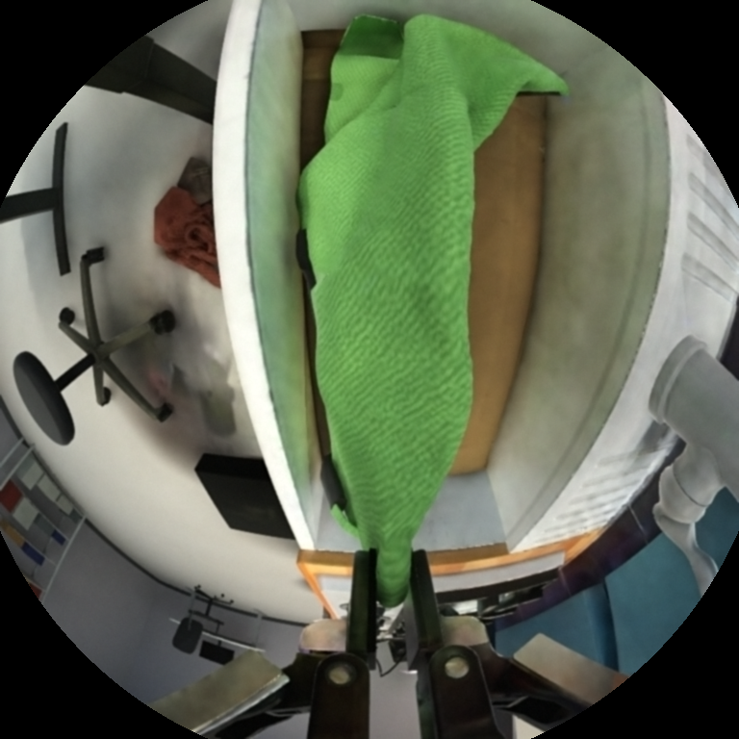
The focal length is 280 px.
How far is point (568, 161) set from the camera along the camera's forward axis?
9.7cm

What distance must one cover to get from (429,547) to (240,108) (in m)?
0.258

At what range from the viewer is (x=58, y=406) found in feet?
1.188

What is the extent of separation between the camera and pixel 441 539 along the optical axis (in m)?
0.179

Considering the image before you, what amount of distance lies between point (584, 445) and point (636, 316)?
6.8 cm

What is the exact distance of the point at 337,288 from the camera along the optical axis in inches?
2.85

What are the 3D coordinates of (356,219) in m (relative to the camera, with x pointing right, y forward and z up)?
(-0.004, 0.081, 0.048)

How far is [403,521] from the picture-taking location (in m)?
0.068

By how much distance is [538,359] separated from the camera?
0.162 m

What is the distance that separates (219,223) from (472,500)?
0.250 metres

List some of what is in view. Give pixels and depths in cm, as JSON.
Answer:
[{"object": "green towel", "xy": [364, 291], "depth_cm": 6.7}, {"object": "stool", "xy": [99, 352], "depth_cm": 58.7}]

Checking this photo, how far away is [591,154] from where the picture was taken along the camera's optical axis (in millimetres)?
77

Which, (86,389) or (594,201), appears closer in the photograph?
(594,201)

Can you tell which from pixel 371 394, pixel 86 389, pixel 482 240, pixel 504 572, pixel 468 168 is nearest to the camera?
pixel 468 168

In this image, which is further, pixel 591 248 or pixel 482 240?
pixel 482 240

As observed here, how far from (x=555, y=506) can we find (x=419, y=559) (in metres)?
0.115

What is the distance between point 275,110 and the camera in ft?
0.229

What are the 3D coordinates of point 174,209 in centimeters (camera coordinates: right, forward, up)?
(-47.6, 48.2, 39.2)
